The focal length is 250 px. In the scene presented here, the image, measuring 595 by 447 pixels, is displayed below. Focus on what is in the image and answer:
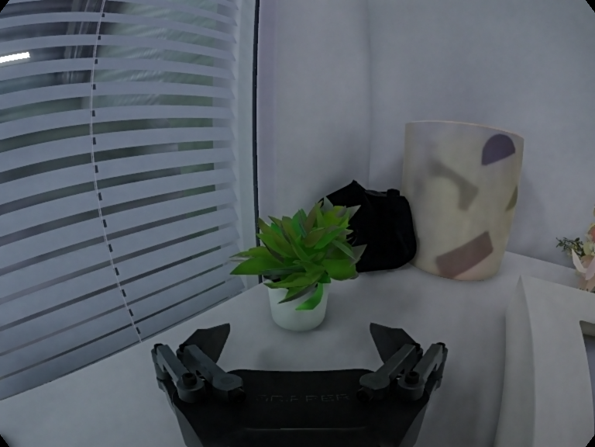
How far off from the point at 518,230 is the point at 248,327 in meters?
0.462

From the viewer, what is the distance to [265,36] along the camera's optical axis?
21.5 centimetres

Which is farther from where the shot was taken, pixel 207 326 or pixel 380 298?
pixel 380 298

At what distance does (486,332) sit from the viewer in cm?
17.6

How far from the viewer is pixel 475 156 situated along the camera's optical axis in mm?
222

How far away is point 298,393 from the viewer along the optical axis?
0.250 ft

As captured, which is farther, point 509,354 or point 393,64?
point 393,64

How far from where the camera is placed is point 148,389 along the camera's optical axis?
0.129 metres

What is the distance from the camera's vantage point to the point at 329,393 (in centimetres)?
7.6

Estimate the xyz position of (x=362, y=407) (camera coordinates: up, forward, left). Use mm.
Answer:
(-61, 66, -22)

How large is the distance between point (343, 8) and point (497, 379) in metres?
0.531

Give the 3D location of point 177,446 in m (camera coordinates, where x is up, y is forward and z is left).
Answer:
(-0.130, 0.093, 0.070)

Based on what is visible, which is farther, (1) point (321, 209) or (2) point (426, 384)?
(1) point (321, 209)

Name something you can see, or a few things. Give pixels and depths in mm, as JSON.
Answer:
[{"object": "cream patterned round bin", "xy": [462, 194], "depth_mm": 241}, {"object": "small green plant", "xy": [309, 265], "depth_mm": 161}]

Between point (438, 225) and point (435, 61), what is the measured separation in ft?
1.048

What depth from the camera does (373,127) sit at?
0.466 m

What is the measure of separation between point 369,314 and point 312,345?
6.8 centimetres

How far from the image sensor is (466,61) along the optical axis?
12.20 inches
